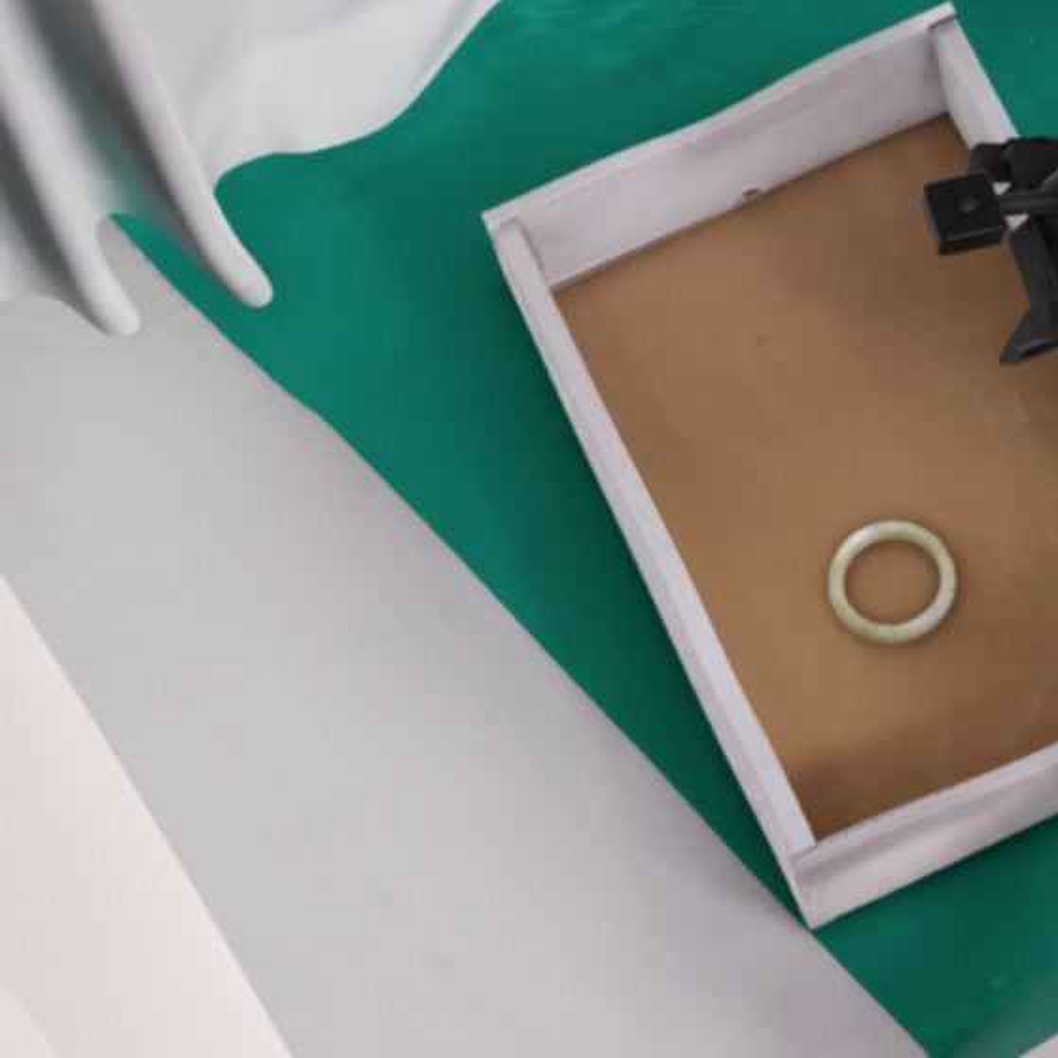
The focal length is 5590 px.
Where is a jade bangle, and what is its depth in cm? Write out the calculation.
Pixel: (943, 557)
Endpoints: (828, 581), (955, 581)
Size in pixels = 955 - 828 = 127 px
Real size ~ 8.0 cm
Distance from the camera = focal length * real size / size in pixels = 5590 * 8.0 / 127 = 352.1 cm
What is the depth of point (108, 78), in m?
3.395
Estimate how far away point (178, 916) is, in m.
2.185
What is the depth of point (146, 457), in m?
3.643
